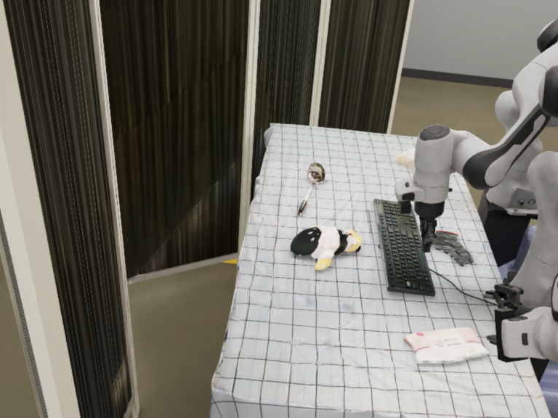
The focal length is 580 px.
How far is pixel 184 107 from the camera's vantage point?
2.20 meters

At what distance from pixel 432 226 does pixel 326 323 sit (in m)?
0.36

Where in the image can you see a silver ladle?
[313,176]

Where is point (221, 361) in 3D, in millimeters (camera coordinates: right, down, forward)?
(-123, 331, 1269)

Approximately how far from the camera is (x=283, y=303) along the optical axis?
1.44 meters

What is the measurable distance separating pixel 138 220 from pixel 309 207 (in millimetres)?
849

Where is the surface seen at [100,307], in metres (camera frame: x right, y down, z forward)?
(-0.468, 0.259, 1.561)

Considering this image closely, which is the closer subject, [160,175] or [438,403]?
[438,403]

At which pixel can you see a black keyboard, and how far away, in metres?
[410,266], 1.561 metres

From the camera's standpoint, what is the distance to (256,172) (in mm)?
2575

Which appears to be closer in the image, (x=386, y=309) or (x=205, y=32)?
(x=386, y=309)

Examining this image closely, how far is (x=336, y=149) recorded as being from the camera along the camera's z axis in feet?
7.13

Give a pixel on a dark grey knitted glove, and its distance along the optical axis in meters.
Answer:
[447,244], 1.675 meters

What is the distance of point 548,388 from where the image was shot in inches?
66.12

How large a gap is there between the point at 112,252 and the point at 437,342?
0.88m

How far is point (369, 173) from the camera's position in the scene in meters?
2.04

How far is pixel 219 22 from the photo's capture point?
2.10m

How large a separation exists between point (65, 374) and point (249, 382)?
0.77m

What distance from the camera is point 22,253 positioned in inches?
16.65

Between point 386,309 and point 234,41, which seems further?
point 234,41
